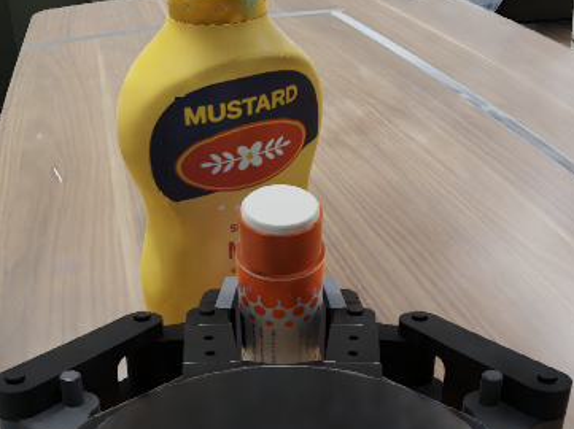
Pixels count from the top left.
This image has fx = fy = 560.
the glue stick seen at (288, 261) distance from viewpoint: 15.7 cm
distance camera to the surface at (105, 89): 55.1 cm
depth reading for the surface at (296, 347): 17.8 cm
